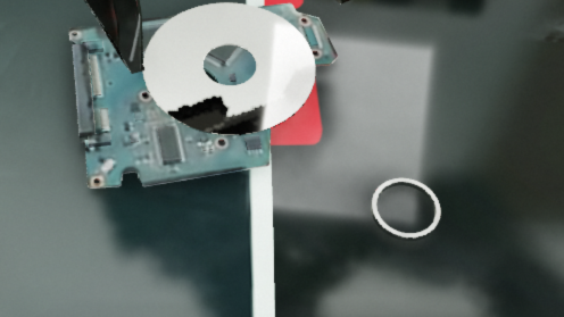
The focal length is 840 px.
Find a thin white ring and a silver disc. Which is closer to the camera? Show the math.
Thin white ring: at (421, 186), depth ≈ 29.1 cm
Silver disc: at (207, 27), depth ≈ 32.8 cm
Depths: 29.1 < 32.8
Answer: thin white ring
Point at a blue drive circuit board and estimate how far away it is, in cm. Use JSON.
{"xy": [114, 139], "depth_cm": 29.5}
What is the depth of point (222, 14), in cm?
33.3
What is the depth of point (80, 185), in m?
0.29
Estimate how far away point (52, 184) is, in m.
0.29
